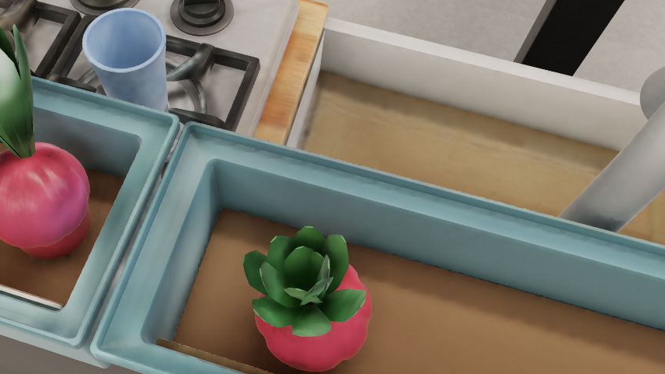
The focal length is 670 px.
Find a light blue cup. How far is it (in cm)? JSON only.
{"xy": [138, 40], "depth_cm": 43.8}
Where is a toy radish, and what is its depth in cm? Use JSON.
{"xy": [17, 202], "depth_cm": 26.5}
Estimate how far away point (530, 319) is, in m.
0.295
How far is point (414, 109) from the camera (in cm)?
58.3
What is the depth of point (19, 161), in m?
0.272
